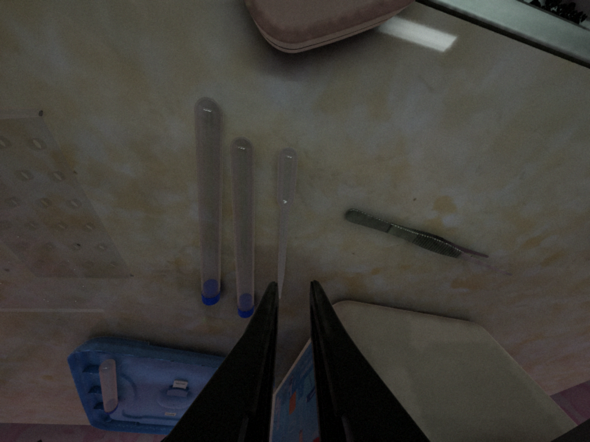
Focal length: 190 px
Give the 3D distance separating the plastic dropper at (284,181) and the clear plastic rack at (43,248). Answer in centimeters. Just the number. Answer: 19.3
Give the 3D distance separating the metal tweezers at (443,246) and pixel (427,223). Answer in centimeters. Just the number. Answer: 2.0
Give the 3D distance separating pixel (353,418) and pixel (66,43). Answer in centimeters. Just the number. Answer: 18.1
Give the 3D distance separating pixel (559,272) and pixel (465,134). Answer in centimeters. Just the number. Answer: 19.4
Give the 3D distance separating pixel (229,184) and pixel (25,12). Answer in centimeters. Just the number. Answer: 10.9
